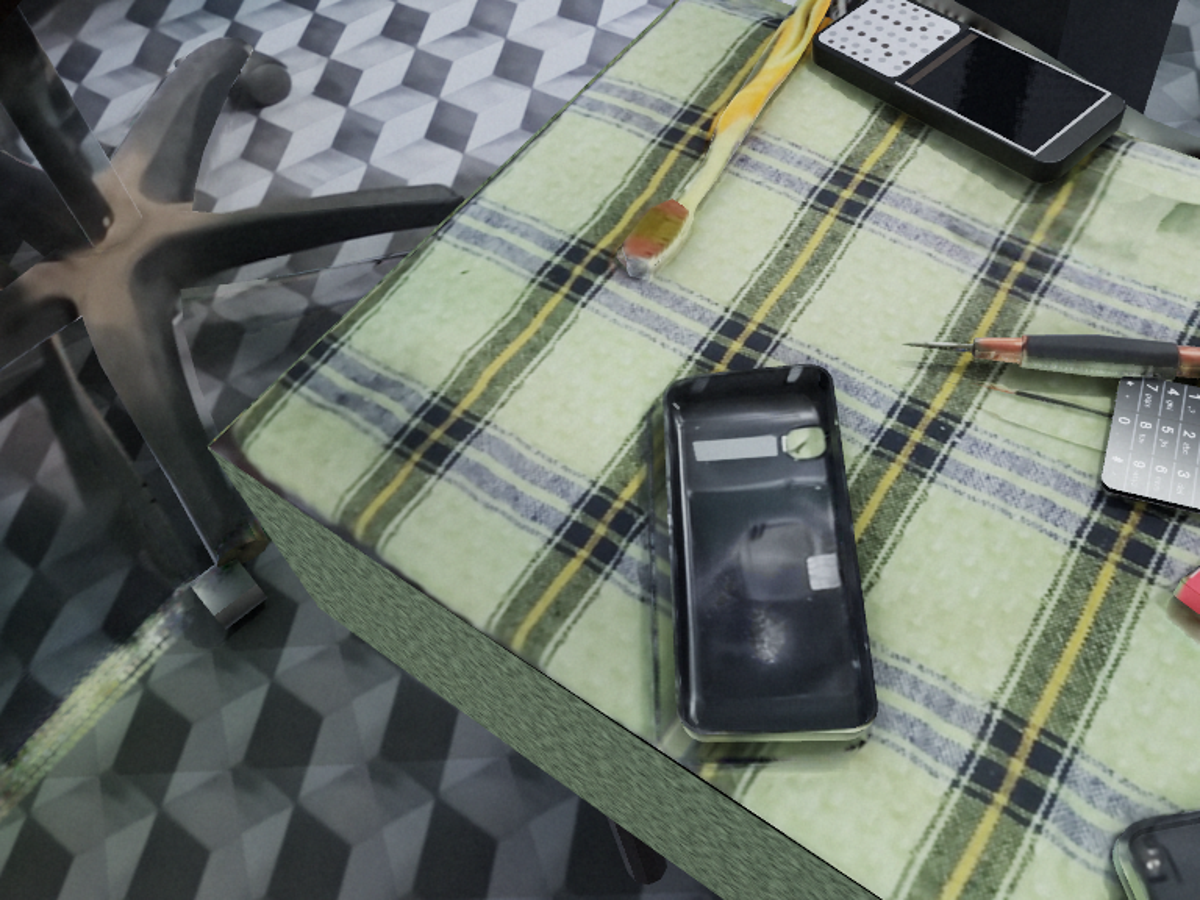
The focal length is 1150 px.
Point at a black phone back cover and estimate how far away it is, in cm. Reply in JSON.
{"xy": [766, 557], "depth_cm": 34.9}
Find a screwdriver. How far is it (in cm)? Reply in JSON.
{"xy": [1119, 350], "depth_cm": 36.6}
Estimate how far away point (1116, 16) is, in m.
0.720
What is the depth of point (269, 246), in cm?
106.7
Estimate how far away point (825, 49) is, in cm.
47.1
